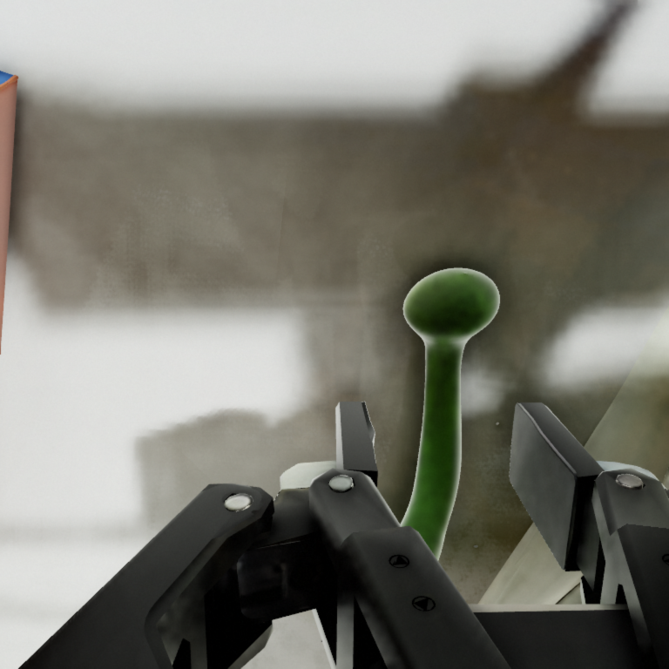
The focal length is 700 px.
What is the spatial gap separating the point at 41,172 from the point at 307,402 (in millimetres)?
82

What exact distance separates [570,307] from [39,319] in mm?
124

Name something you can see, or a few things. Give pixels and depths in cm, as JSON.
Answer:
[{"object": "green utensil", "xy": [438, 296], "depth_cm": 13.9}]

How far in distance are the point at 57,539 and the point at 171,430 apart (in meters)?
0.060

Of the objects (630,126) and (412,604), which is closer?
(412,604)

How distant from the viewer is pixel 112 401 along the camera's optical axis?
0.177m

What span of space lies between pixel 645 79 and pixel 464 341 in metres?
0.061

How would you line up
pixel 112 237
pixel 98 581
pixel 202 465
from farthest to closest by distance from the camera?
pixel 98 581, pixel 202 465, pixel 112 237

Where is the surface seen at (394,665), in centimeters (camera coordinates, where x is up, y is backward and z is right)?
(-3.9, -8.1, 0.7)

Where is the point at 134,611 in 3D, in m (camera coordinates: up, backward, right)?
(-0.036, -0.091, -0.026)

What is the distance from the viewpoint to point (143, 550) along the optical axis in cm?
10.4

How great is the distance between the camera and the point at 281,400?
7.01 inches

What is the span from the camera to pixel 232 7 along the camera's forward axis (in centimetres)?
12.3

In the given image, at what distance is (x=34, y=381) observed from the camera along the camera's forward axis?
17.3 centimetres

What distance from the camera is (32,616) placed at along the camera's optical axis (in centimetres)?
23.3

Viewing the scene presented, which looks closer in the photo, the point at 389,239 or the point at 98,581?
the point at 389,239

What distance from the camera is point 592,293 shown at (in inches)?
6.32

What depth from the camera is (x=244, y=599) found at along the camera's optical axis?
0.116 meters
